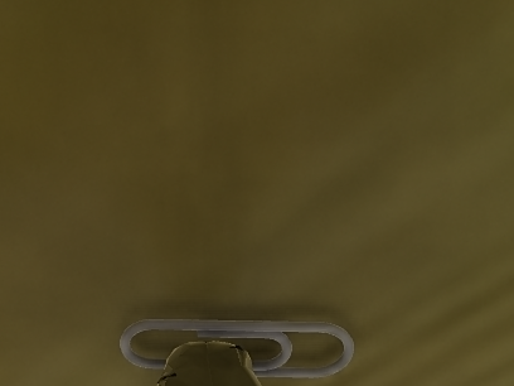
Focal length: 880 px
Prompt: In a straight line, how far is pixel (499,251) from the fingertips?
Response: Approx. 3.7cm

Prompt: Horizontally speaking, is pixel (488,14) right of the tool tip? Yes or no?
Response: Yes

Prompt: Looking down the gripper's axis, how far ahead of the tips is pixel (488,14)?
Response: Approx. 0.9cm

